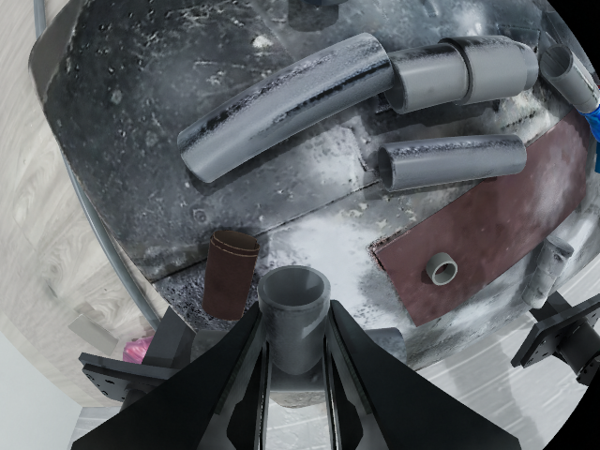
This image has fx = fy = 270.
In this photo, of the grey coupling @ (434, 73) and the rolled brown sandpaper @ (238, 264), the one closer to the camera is the grey coupling.
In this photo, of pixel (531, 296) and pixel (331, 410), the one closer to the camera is pixel (331, 410).
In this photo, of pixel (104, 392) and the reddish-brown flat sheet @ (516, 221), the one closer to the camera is the reddish-brown flat sheet @ (516, 221).
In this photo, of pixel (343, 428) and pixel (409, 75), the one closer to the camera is pixel (343, 428).
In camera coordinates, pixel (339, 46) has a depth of 10 centimeters.
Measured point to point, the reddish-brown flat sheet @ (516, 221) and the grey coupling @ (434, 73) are 15 centimeters apart.
